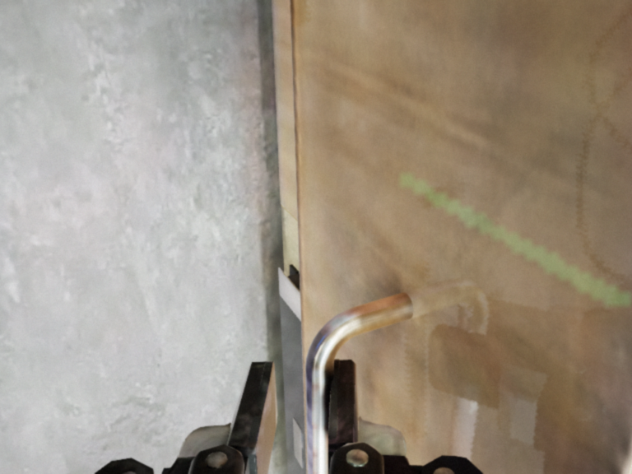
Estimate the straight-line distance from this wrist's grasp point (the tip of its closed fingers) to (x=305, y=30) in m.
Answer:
0.110

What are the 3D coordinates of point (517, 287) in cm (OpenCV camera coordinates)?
(4.2, 1.1, 12.5)

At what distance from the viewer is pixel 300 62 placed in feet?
0.657

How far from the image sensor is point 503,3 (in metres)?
0.112

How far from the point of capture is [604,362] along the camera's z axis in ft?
0.352

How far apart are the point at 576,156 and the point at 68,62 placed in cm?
81.5

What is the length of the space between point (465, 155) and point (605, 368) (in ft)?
0.169

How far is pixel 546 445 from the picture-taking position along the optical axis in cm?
12.7

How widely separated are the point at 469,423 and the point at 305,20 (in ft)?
0.418

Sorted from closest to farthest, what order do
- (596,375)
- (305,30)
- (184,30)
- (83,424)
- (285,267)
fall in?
(596,375), (305,30), (184,30), (285,267), (83,424)

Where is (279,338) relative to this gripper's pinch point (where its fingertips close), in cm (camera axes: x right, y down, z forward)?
(-6.4, 14.4, 95.9)

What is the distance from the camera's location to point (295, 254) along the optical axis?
0.900 m

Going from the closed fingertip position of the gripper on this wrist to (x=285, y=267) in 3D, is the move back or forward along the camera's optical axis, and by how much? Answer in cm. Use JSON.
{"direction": "forward", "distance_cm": 76.7}

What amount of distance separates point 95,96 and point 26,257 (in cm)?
24.9

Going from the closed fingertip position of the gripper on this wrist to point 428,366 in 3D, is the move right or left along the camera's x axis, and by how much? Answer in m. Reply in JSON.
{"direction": "right", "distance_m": 0.034}

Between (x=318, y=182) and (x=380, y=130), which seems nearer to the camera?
(x=380, y=130)

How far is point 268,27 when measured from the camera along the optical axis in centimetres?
89.3

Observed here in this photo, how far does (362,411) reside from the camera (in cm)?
21.4

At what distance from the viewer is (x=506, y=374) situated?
0.134 metres

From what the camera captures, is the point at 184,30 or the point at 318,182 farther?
the point at 184,30

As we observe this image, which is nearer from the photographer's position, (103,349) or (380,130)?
(380,130)

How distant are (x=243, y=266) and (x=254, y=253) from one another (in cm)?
2.9

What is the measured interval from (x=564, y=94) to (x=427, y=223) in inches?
2.14

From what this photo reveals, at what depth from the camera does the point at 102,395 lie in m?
1.029

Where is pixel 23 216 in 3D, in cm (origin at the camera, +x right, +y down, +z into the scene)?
(-39.7, -2.7, 85.9)

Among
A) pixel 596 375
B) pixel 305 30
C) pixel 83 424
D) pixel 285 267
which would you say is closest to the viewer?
pixel 596 375

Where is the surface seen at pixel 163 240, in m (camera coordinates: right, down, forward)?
(-0.235, 0.006, 0.961)
